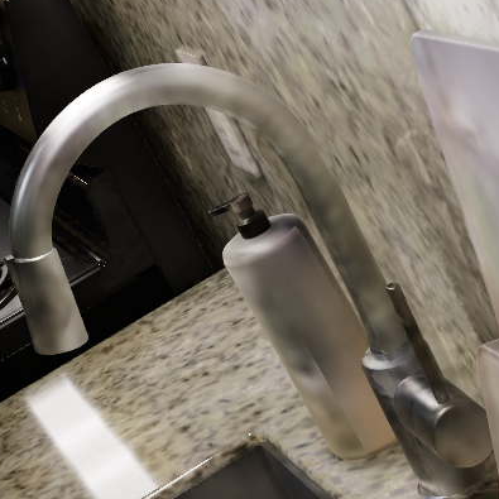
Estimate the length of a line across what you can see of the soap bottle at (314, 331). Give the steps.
Real span: about 21.6 cm
Opposite edges: (237, 195), (382, 450)
Span in pixels = sqrt((382 - 237)^2 + (450 - 195)^2) = 293 px
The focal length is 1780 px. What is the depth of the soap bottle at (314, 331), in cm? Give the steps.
Distance = focal length * real span / span in pixels = 1780 * 21.6 / 293 = 131.2 cm
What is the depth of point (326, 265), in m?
1.280
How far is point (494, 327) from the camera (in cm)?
116.0
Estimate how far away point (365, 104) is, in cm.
114.9
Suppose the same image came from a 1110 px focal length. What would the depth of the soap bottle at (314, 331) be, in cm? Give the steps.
Distance = focal length * real span / span in pixels = 1110 * 21.6 / 293 = 81.8 cm
